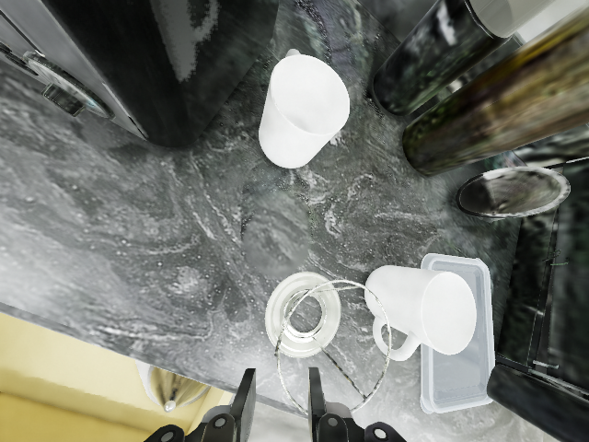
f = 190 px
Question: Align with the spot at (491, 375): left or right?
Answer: The spot at (491, 375)? right.

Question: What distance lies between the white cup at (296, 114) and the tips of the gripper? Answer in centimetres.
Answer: roughly 27.6 cm

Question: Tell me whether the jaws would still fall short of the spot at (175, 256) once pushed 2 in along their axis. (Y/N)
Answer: Y.

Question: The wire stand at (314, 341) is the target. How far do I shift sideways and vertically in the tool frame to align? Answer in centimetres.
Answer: The gripper should go 3.2 cm right and 2.7 cm down.

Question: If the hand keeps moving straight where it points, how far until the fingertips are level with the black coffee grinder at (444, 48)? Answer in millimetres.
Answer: Approximately 63 mm.

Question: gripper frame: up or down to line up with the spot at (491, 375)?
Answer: To aim directly at the spot at (491, 375), the end effector must shift, in its own frame, down.

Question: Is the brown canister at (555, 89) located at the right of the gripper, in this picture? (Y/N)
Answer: Y.

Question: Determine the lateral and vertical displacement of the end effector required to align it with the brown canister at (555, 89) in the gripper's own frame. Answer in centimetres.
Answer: To line the gripper up with the brown canister at (555, 89) in its own frame, it should move 24.4 cm right and 22.9 cm up.

